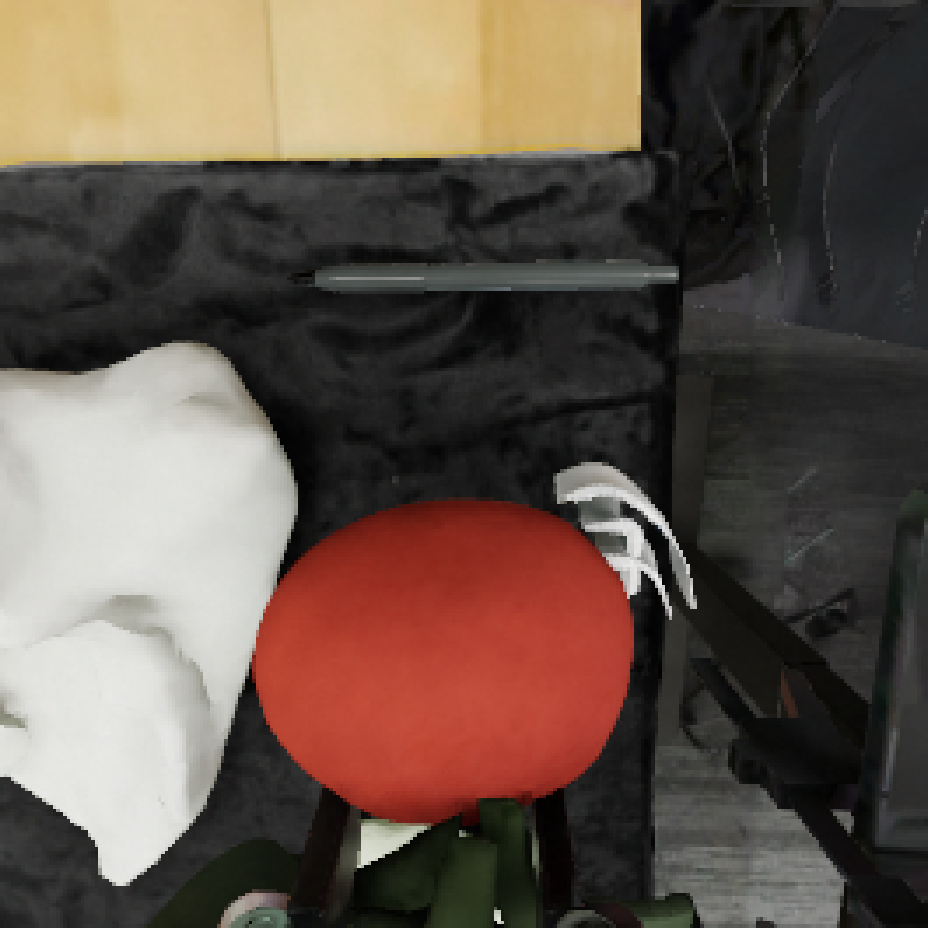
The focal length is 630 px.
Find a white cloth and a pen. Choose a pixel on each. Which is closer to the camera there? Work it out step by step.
White cloth: at (103, 513), depth ≈ 20.0 cm
Pen: at (534, 278), depth ≈ 23.0 cm
Comparison: 20.0 < 23.0
Answer: white cloth
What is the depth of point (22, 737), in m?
0.262
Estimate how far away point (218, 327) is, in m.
0.241
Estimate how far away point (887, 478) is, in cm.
117.6
